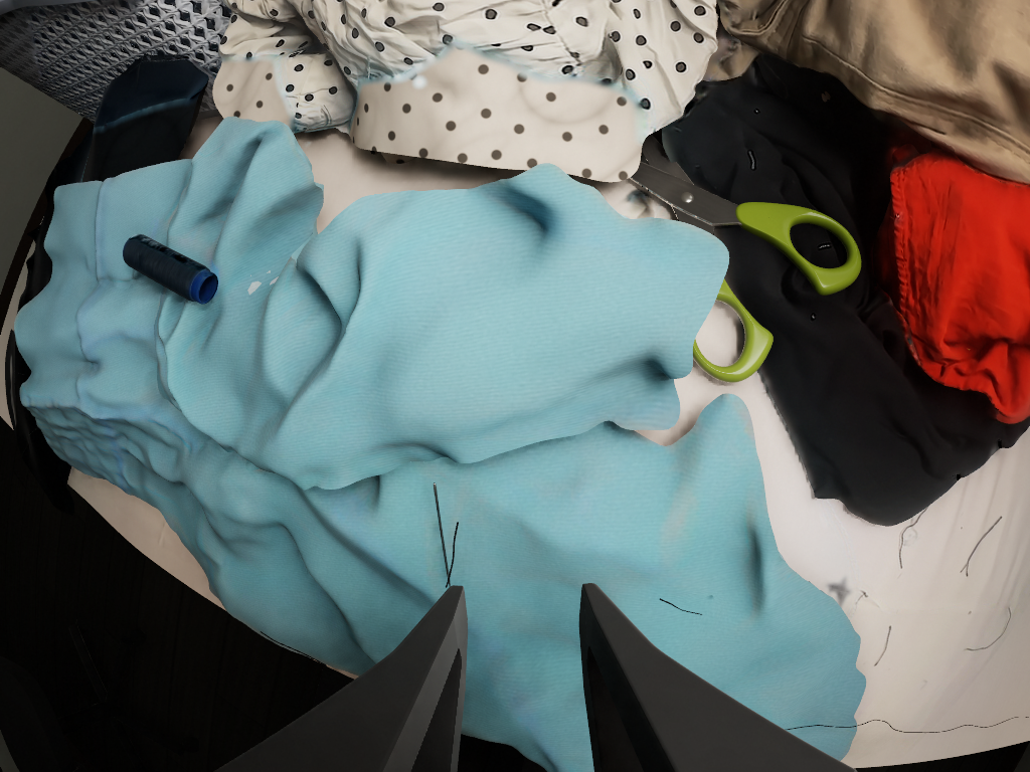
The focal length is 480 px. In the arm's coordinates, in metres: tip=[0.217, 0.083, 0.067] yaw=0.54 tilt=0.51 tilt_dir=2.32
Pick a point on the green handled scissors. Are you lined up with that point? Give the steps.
Green handled scissors: at (708, 208)
Going straight down, the gripper lands at: (544, 549)
Error right in the image ≈ 0.084 m
Error up in the image ≈ 0.151 m
Image right, in the arm's axes = (cos(yaw), sin(yaw)) = (cos(0.54), sin(0.54)) = (0.858, 0.514)
Image up, in the arm's axes = (-sin(yaw), cos(yaw)) = (-0.514, 0.858)
Move = error right × image right + error up × image up = 0.084 × (0.858, 0.514) + 0.151 × (-0.514, 0.858) = (-0.006, 0.173) m
Target = tip + move = (0.217, 0.083) + (-0.006, 0.173) = (0.211, 0.256) m
Distance to move = √((-0.006)² + 0.173²) = 0.173 m
Lined up (within 0.02 m)? 0.173 ≥ 0.02, so no
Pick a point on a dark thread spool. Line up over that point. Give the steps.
Dark thread spool: at (186, 285)
Going straight down, the gripper lands at: (544, 549)
Error right in the image ≈ -0.152 m
Error up in the image ≈ 0.108 m
Image right, in the arm's axes = (cos(yaw), sin(yaw)) = (cos(0.54), sin(0.54)) = (0.858, 0.514)
Image up, in the arm's axes = (-sin(yaw), cos(yaw)) = (-0.514, 0.858)
Move = error right × image right + error up × image up = -0.152 × (0.858, 0.514) + 0.108 × (-0.514, 0.858) = (-0.186, 0.015) m
Target = tip + move = (0.217, 0.083) + (-0.186, 0.015) = (0.031, 0.098) m
Distance to move = √((-0.186)² + 0.015²) = 0.187 m
Already lined up (within 0.02 m)? 0.187 ≥ 0.02, so no
